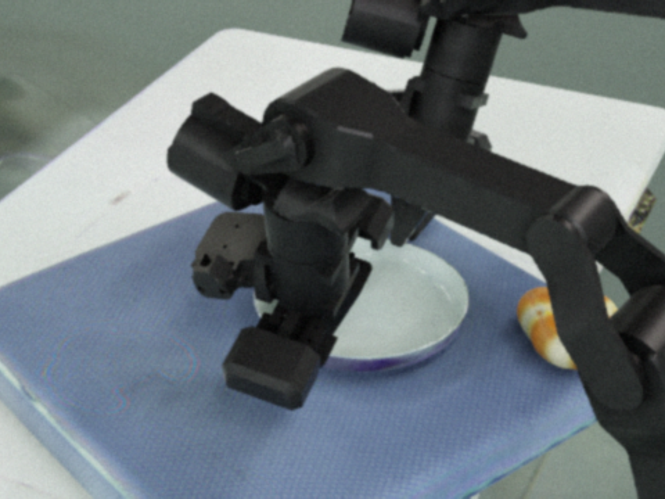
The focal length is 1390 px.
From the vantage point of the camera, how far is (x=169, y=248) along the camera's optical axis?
1270 millimetres

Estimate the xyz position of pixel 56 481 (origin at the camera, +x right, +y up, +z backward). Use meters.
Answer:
(-0.216, -0.181, -1.080)

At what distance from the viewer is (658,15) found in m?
1.130

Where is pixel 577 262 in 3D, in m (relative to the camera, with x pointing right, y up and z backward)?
(0.140, -0.008, -0.797)

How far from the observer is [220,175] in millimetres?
943

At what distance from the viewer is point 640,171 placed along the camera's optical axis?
1.504 metres

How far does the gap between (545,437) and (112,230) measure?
519mm

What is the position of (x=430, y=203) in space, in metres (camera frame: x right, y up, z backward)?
(0.060, 0.028, -0.851)

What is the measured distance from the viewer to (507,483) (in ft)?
7.433

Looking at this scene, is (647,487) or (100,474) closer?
(647,487)

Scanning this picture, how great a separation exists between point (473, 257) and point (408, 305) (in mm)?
111

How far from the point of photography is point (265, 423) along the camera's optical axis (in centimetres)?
105.6

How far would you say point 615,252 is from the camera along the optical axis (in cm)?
84.0

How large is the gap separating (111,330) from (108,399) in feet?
0.290

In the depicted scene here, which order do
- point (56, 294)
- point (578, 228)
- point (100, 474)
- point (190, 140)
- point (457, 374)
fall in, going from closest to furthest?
1. point (578, 228)
2. point (190, 140)
3. point (100, 474)
4. point (457, 374)
5. point (56, 294)

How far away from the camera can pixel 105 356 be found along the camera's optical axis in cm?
112.9

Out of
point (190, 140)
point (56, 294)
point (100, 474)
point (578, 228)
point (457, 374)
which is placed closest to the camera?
point (578, 228)

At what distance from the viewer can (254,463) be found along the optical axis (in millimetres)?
1019

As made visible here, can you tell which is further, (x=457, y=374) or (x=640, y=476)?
(x=457, y=374)

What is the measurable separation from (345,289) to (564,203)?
24.1 centimetres

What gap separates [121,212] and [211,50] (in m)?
0.408

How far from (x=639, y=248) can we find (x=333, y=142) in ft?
0.644
